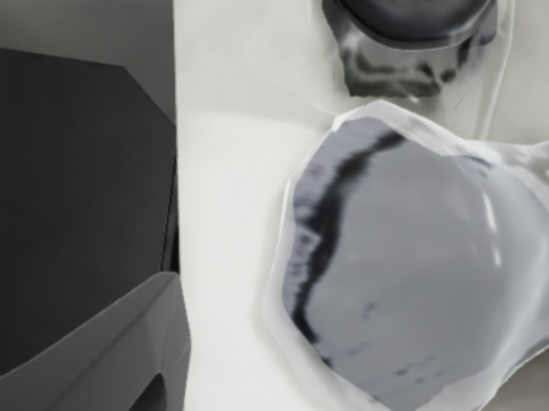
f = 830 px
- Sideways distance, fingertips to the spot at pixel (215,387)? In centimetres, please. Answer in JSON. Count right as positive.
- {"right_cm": -5.7}
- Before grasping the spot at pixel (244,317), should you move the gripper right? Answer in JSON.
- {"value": false}
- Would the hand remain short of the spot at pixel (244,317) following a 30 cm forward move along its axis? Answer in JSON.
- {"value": false}
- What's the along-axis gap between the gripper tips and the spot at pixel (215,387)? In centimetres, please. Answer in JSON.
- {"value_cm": 9.9}
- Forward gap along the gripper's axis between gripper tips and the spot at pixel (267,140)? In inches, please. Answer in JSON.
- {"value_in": 6.8}
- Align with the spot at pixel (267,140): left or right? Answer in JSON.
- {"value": "left"}
